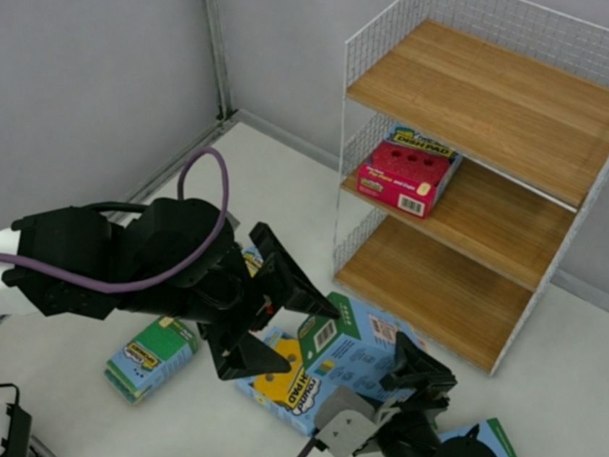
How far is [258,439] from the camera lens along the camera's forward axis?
886 mm

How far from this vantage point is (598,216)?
0.954 metres

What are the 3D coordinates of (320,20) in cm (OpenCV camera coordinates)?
(2.6, -35.5, 103.9)

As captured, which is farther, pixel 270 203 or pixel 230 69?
pixel 230 69

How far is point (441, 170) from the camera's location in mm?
816

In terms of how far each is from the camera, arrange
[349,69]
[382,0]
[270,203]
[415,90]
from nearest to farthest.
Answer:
[415,90] < [382,0] < [349,69] < [270,203]

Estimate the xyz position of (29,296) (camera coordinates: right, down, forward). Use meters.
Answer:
(-0.222, 0.055, 0.487)

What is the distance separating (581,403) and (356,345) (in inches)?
18.69

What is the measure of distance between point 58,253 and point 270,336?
1.659 ft

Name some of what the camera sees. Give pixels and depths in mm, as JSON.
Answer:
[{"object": "wire shelf", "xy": [447, 73], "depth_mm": 746}]

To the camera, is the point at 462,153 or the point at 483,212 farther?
the point at 483,212

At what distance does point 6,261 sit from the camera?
469mm

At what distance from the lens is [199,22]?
1181mm

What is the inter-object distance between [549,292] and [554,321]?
0.181 feet

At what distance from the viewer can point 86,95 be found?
1.035 meters

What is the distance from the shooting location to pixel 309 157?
1255 millimetres

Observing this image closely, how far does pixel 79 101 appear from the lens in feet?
3.369

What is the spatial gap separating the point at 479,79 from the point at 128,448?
0.695 m
